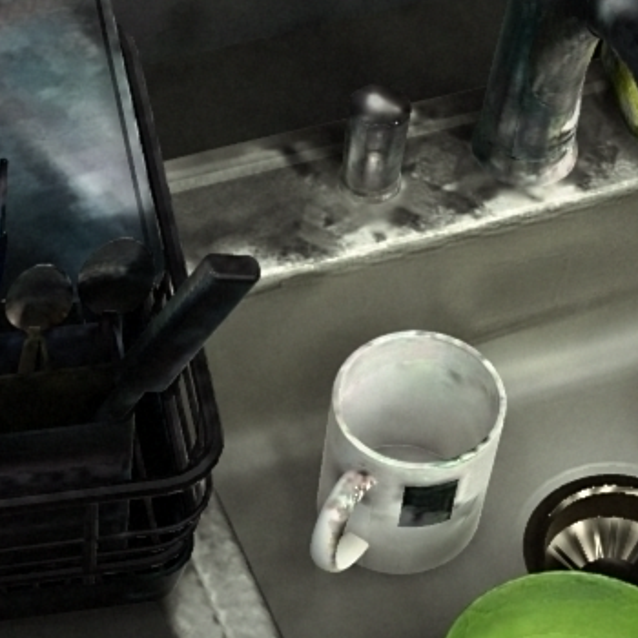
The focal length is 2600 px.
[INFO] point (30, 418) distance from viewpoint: 1.093 m.
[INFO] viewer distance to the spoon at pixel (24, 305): 1.074 m.
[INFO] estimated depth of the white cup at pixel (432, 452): 1.385 m.
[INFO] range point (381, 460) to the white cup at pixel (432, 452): 0.124 m.
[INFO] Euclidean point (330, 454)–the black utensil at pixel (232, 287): 0.339 m.
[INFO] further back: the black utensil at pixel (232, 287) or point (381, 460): Point (381, 460).
